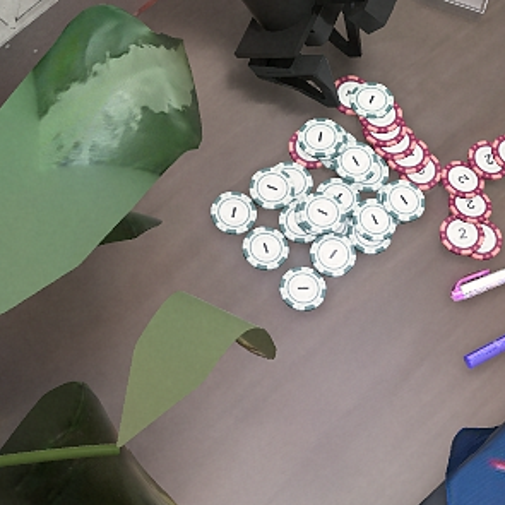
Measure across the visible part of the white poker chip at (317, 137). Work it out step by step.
Real span ≈ 3.9 cm
Edges: (297, 137), (341, 137)
Span in pixels = 341 − 297 = 44 px
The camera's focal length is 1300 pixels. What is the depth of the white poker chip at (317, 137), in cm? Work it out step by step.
Distance = focal length × real span ÷ span in pixels = 1300 × 3.9 ÷ 44 = 115.2 cm
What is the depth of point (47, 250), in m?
0.69
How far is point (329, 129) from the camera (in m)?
1.14
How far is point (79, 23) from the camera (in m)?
0.74
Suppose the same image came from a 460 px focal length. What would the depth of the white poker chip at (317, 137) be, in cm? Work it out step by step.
Distance = focal length × real span ÷ span in pixels = 460 × 3.9 ÷ 44 = 40.8 cm
